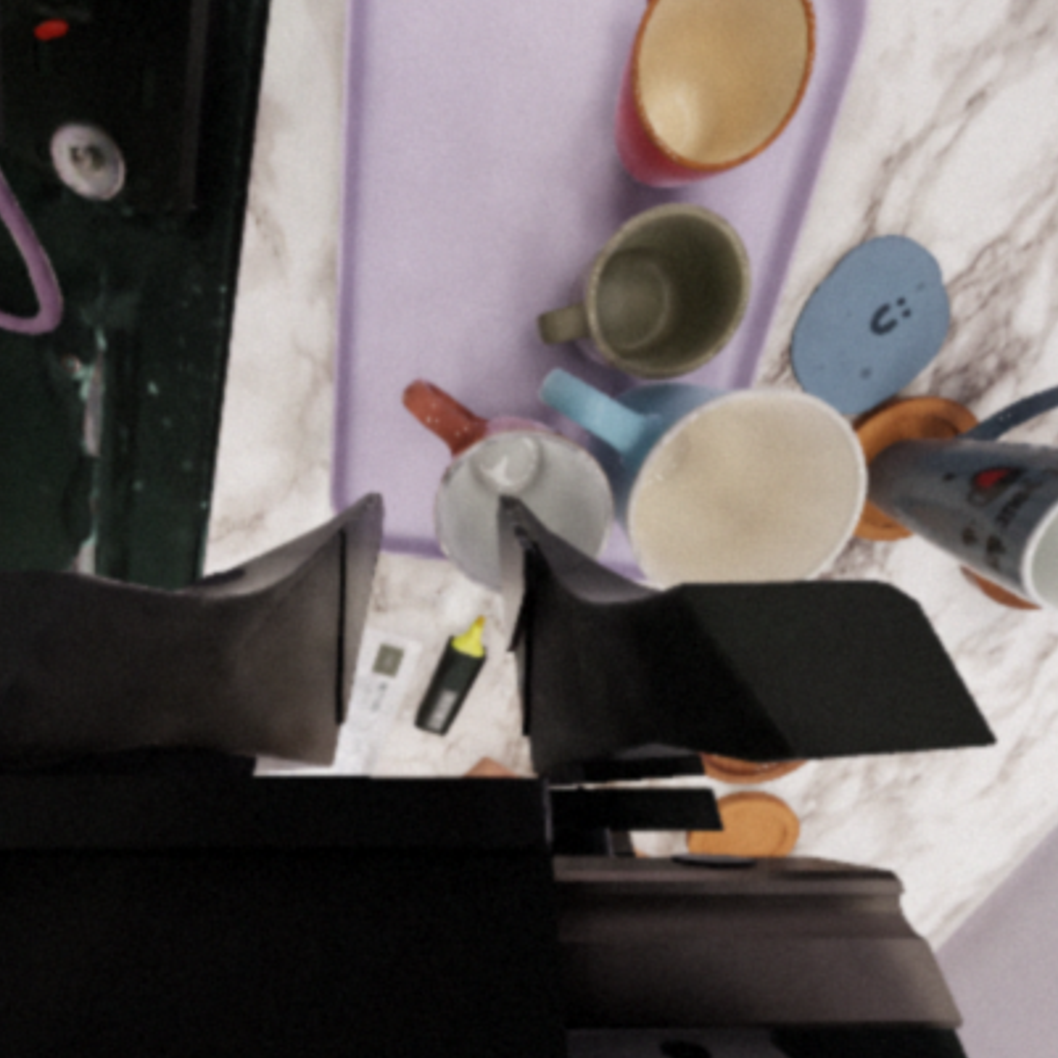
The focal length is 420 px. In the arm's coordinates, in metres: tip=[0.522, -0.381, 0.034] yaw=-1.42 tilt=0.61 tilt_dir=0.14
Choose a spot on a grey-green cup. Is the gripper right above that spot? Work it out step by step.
Grey-green cup: pixel (695, 294)
Spot straight below the gripper: (449, 477)
Offset right in the image ~ 0.113 m
Offset up in the image ~ 0.073 m
Image right, in the arm's axes = (cos(yaw), sin(yaw)) = (cos(-1.42), sin(-1.42)) = (0.150, -0.989)
Image up, in the arm's axes = (-sin(yaw), cos(yaw)) = (0.989, 0.150)
Move = offset right * image right + offset up * image up = 0.113 * (0.150, -0.989) + 0.073 * (0.989, 0.150) = (0.089, -0.101) m
New position = tip + move = (0.522, -0.381) + (0.089, -0.101) = (0.611, -0.482) m
Length of the move = sqrt(0.089**2 + (-0.101)**2) = 0.135 m
Lined up (within 0.02 m)? 0.135 >= 0.02, so no
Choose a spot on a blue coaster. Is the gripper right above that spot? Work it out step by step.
Blue coaster: pixel (895, 299)
Spot straight below the gripper: (449, 477)
Offset right in the image ~ 0.234 m
Offset up in the image ~ 0.077 m
Image right, in the arm's axes = (cos(yaw), sin(yaw)) = (cos(-1.42), sin(-1.42)) = (0.150, -0.989)
Image up, in the arm's axes = (-sin(yaw), cos(yaw)) = (0.989, 0.150)
Move = offset right * image right + offset up * image up = 0.234 * (0.150, -0.989) + 0.077 * (0.989, 0.150) = (0.111, -0.220) m
New position = tip + move = (0.522, -0.381) + (0.111, -0.220) = (0.633, -0.601) m
Length of the move = sqrt(0.111**2 + (-0.220)**2) = 0.246 m
Lined up (within 0.02 m)? 0.246 >= 0.02, so no
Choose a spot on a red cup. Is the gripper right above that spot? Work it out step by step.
Red cup: pixel (711, 67)
Spot straight below the gripper: (449, 477)
Offset right in the image ~ 0.107 m
Offset up in the image ~ 0.163 m
Image right, in the arm's axes = (cos(yaw), sin(yaw)) = (cos(-1.42), sin(-1.42)) = (0.150, -0.989)
Image up, in the arm's axes = (-sin(yaw), cos(yaw)) = (0.989, 0.150)
Move = offset right * image right + offset up * image up = 0.107 * (0.150, -0.989) + 0.163 * (0.989, 0.150) = (0.177, -0.081) m
New position = tip + move = (0.522, -0.381) + (0.177, -0.081) = (0.699, -0.462) m
Length of the move = sqrt(0.177**2 + (-0.081)**2) = 0.195 m
Lined up (within 0.02 m)? 0.195 >= 0.02, so no
